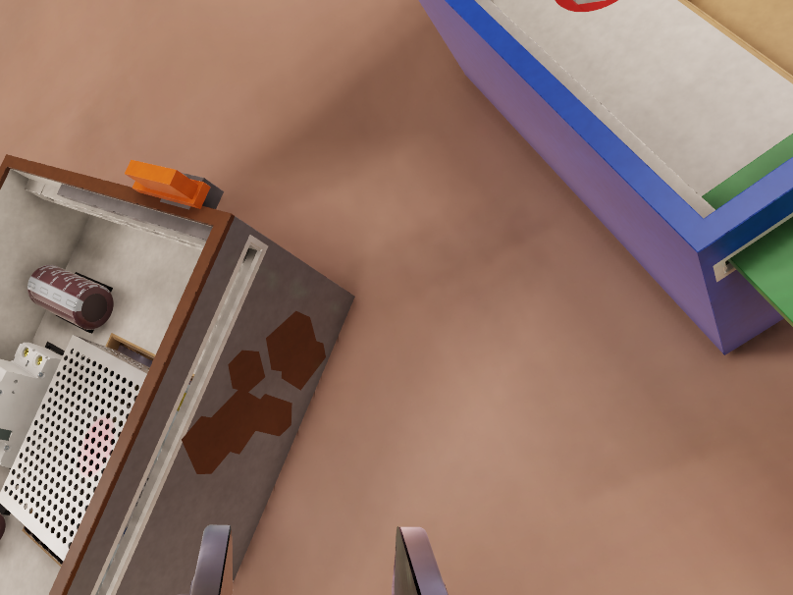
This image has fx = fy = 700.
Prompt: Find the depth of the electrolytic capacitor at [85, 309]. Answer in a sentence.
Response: Measured from the camera, the electrolytic capacitor at [85, 309] is 449 mm away.

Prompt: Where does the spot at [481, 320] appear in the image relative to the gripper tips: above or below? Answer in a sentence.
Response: In the image, the spot at [481, 320] is above the gripper tips.

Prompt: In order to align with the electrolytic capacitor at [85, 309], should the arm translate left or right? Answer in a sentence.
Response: The electrolytic capacitor at [85, 309] lies to the gripper's left.

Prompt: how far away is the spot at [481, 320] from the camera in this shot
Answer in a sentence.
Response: Looking through the camera, the spot at [481, 320] is about 372 mm away.

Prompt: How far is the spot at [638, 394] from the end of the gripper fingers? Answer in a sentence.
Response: From the end effector fingertips to the spot at [638, 394] it is 208 mm.

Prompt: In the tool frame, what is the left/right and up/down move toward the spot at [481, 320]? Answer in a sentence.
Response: In the wrist camera view, aligning the jaws with the spot at [481, 320] takes a move of 96 mm to the right and 6 mm up.

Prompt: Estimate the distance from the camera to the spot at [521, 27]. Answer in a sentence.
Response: Measured from the camera, the spot at [521, 27] is 354 mm away.

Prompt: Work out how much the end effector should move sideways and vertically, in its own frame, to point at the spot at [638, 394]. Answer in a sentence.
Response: The in-plane displacement from the gripper axis to the spot at [638, 394] amounts to 154 mm to the right and 12 mm down.

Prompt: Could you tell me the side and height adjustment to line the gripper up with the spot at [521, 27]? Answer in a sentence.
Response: For a straight-on approach to the spot at [521, 27], shift the end effector 112 mm to the right and 155 mm up.

